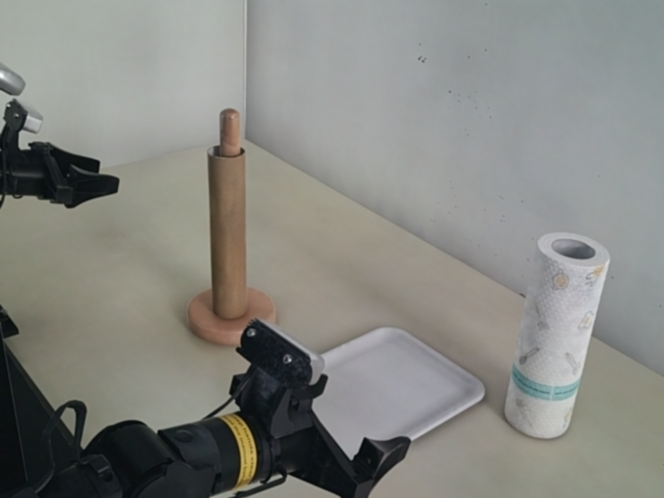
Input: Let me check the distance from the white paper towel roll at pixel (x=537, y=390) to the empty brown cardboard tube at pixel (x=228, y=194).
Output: 46.0 centimeters
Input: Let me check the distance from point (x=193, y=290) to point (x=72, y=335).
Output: 20.1 centimeters
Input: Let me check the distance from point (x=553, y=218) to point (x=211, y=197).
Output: 50.9 centimeters
